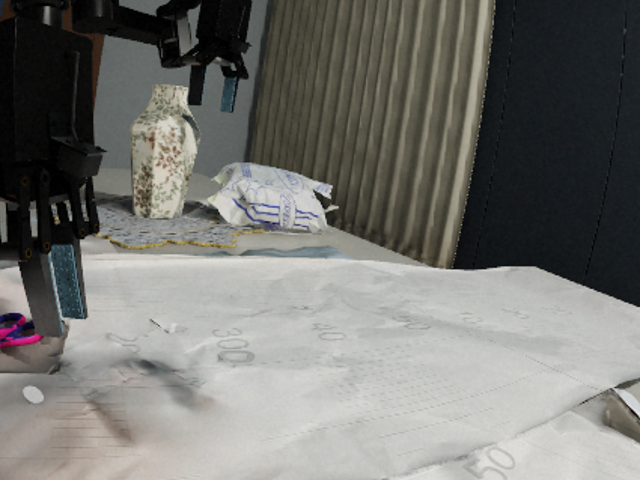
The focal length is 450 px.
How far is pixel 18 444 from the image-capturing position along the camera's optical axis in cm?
20.5

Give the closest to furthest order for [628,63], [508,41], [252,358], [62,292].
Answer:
[62,292], [252,358], [628,63], [508,41]

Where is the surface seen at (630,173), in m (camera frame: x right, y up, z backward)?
(1.054, 0.225, -1.248)

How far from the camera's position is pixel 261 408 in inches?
11.76

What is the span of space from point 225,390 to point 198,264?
0.266 metres

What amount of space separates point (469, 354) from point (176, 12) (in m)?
0.919

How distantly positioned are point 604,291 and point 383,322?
1.253m

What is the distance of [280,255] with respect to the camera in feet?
2.133

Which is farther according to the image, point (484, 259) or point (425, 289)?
point (484, 259)

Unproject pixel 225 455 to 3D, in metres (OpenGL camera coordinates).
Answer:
(-0.056, -0.129, -0.242)

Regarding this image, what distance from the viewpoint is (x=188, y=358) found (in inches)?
13.91

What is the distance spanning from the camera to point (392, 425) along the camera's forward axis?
29.3cm

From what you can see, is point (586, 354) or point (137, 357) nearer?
point (137, 357)

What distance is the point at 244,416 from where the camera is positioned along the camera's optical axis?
0.287 m

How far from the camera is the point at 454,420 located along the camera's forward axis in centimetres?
30.3

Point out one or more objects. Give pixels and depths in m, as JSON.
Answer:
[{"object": "pink handled scissors", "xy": [9, 337], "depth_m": 0.305}, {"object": "cream floral vase", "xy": [160, 157], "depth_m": 0.787}, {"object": "long white paper sheet", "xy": [59, 464], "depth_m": 0.201}]

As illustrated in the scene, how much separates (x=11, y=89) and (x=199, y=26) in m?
0.486

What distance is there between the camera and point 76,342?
0.339 meters
